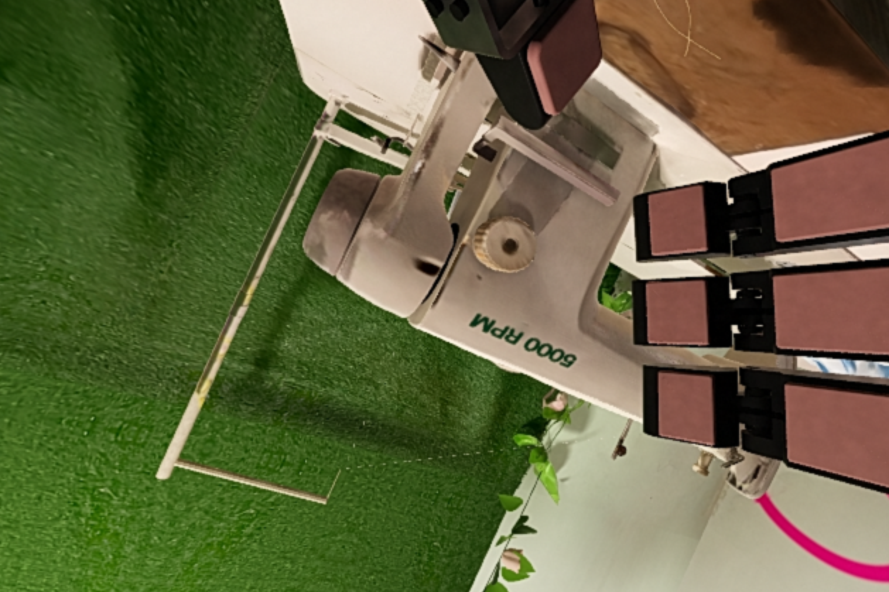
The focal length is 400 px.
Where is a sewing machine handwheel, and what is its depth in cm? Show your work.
Pixel: (345, 185)
Opposite edges: (315, 263), (359, 171)
Size in pixels = √((359 - 315)² + (263 - 171)²) = 102 px
Physical size ≈ 7.4 cm
Distance = focal length · physical size / size in pixels = 400 · 7.4 / 102 = 29.0 cm
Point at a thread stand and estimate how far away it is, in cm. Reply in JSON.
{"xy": [239, 305], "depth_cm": 53.9}
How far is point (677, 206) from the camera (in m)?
0.144
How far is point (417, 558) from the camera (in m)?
0.860
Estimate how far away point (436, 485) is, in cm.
84.7
